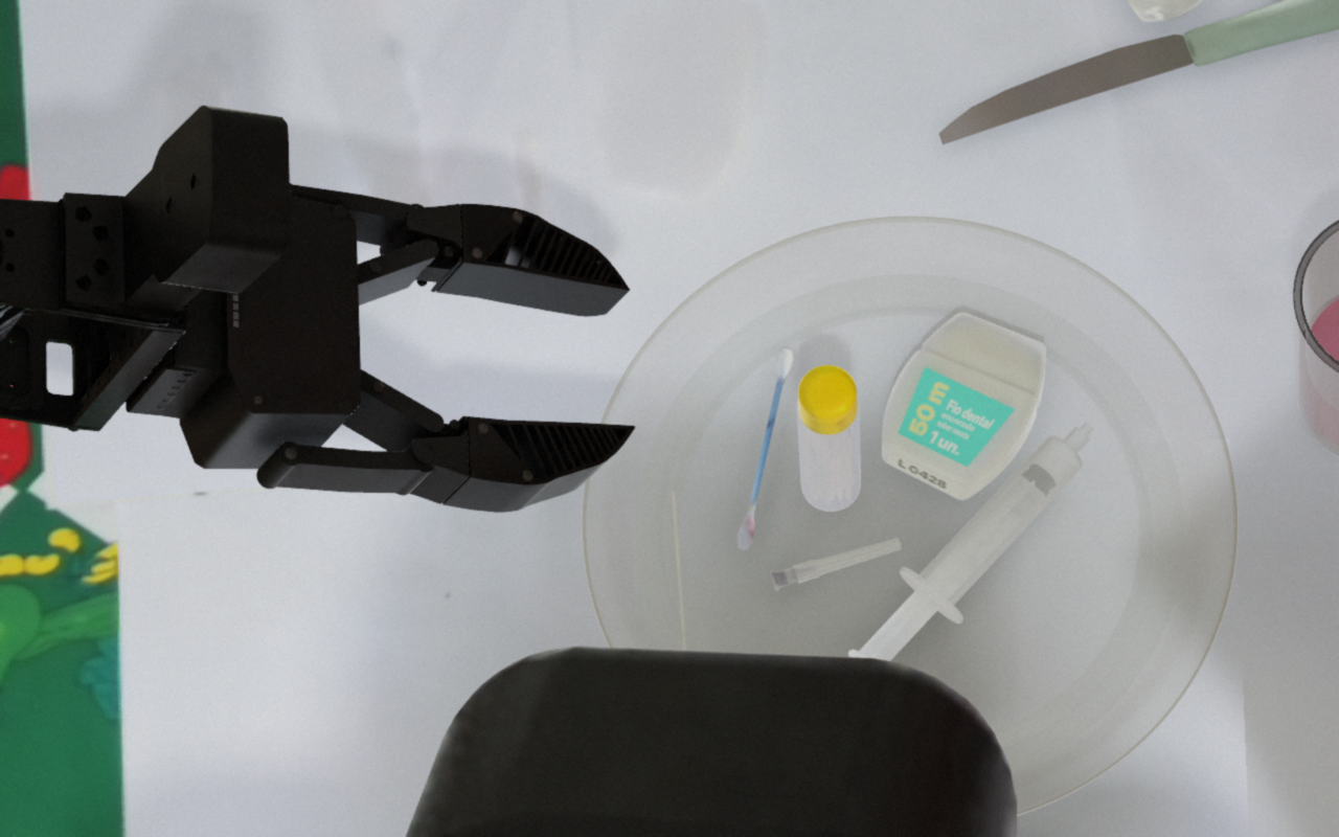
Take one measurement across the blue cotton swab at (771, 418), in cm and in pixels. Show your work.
Actual span: about 8.0 cm
Edge pixels: (742, 549), (787, 348)
Span in the image = sqrt((787 - 742)^2 + (549 - 348)^2) = 206 px
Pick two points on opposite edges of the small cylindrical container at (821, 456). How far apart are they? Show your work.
Actual span: about 2.2 cm
Edge pixels: (799, 457), (860, 455)
Span in the image = sqrt((860 - 799)^2 + (457 - 455)^2) = 61 px
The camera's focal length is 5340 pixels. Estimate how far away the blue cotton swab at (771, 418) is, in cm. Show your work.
Distance from the camera = focal length * actual span / span in the image = 5340 * 8.0 / 206 = 207.4 cm
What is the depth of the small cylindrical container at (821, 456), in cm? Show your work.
Distance from the camera = focal length * actual span / span in the image = 5340 * 2.2 / 61 = 192.6 cm
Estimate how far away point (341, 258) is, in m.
1.784
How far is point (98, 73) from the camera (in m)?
2.039
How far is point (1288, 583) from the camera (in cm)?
194.4
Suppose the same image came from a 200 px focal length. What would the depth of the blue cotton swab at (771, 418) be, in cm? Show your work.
Distance from the camera = focal length * actual span / span in the image = 200 * 8.0 / 206 = 7.8 cm
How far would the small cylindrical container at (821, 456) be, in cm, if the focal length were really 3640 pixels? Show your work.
Distance from the camera = focal length * actual span / span in the image = 3640 * 2.2 / 61 = 131.3 cm
